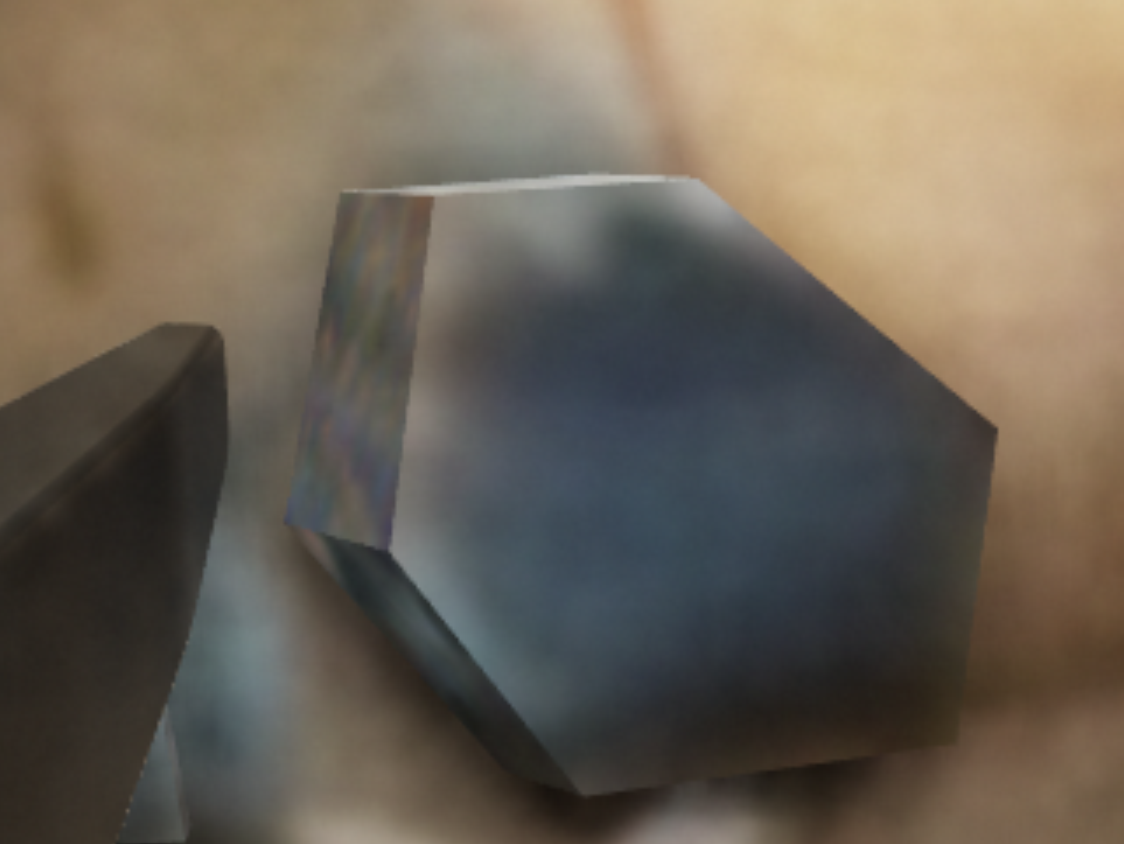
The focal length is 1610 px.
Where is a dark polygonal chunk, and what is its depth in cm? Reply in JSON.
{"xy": [782, 586], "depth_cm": 10.8}
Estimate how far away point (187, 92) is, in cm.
12.8
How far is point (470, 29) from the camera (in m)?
0.130
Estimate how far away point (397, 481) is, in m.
0.106
